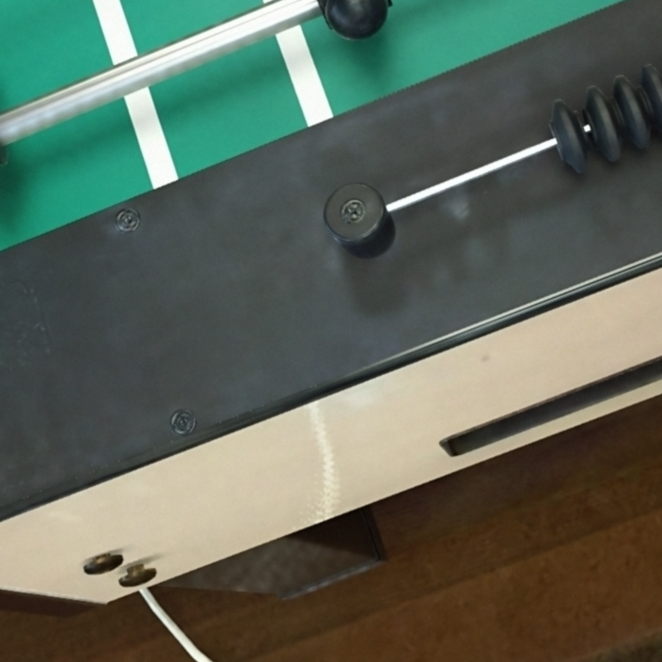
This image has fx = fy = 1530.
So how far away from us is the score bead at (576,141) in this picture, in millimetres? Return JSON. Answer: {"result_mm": 622}
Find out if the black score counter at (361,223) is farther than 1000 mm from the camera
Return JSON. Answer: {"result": false}
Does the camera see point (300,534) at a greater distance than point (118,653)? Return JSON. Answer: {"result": false}
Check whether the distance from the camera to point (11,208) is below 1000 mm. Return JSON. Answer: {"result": true}
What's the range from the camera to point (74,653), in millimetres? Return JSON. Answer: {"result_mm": 1551}
